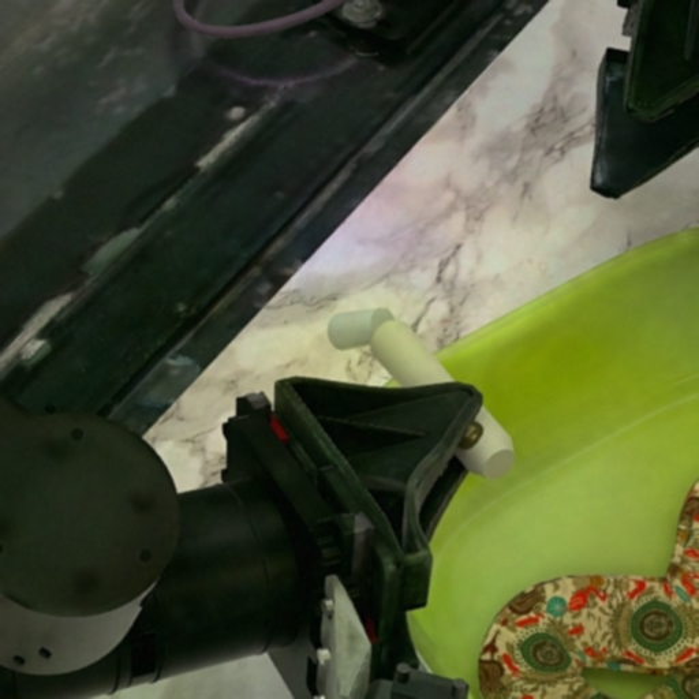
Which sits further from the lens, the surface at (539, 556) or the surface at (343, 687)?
surface at (539, 556)

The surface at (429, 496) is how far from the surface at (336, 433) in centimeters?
5

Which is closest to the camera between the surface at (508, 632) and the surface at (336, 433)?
surface at (336, 433)

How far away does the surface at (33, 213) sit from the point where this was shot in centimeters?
93

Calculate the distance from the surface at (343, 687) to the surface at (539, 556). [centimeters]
32

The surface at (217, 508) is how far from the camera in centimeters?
51

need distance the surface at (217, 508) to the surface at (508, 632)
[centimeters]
26

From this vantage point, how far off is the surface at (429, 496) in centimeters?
58

